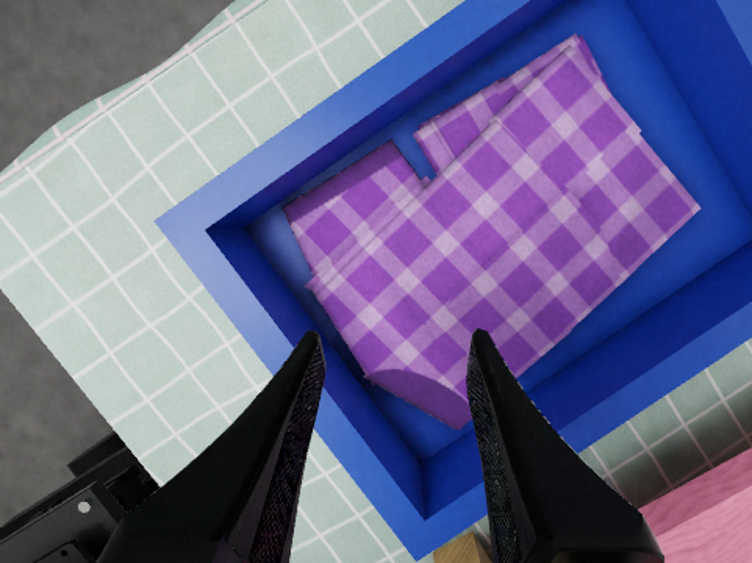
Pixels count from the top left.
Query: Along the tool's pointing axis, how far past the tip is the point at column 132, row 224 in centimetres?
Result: 14.9 cm.
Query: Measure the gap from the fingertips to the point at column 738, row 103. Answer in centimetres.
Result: 28.9 cm.
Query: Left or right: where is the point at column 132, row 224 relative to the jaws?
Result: Left.
